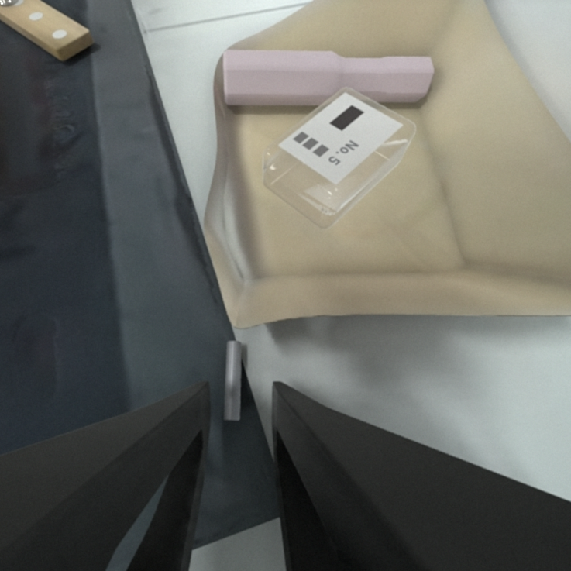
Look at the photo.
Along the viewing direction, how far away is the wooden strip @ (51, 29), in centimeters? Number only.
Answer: 17.2
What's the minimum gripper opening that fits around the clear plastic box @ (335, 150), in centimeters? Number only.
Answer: 5.7
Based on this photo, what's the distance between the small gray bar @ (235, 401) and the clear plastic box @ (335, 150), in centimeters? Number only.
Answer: 10.3
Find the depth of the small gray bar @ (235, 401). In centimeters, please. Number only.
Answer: 10.0
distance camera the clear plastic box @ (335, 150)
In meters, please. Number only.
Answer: 0.118
